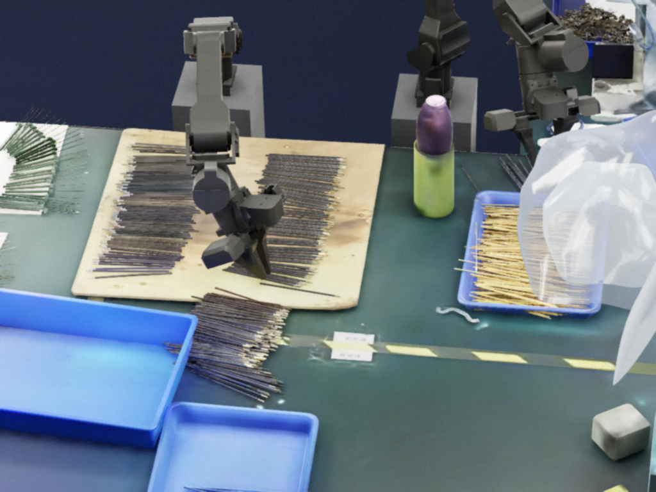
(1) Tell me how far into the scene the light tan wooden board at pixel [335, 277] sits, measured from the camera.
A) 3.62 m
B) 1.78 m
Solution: A) 3.62 m
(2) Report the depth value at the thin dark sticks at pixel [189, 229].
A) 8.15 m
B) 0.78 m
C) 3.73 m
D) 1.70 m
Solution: C) 3.73 m
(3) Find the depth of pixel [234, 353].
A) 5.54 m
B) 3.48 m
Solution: B) 3.48 m
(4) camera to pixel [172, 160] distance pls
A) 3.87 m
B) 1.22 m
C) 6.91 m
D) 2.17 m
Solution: A) 3.87 m
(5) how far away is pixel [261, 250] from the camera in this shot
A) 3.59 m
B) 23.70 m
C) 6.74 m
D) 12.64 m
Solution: A) 3.59 m
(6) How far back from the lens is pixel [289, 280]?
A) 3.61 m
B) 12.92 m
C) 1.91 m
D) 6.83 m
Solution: A) 3.61 m
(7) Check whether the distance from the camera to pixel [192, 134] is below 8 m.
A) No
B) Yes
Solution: B) Yes
